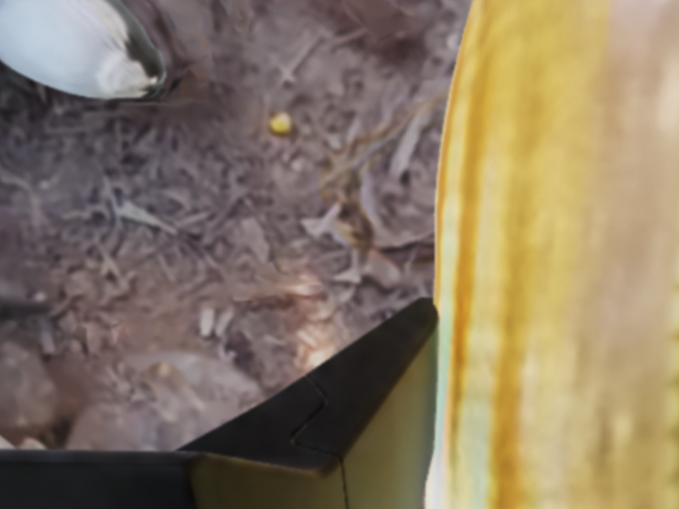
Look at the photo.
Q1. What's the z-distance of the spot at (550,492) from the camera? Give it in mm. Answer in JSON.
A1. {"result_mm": 81}

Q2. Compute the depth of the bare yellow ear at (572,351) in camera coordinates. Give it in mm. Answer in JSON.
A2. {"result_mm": 79}

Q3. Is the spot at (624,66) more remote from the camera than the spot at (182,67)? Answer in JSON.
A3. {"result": false}

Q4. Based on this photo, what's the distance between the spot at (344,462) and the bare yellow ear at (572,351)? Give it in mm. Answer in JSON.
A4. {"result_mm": 34}

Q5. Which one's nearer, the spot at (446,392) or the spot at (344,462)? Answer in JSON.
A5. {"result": "spot at (344,462)"}

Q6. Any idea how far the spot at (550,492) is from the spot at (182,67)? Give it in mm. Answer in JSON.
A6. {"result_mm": 365}

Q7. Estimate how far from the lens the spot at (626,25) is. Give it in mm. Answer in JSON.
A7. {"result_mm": 77}

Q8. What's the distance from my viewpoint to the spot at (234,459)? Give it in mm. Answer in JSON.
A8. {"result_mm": 44}

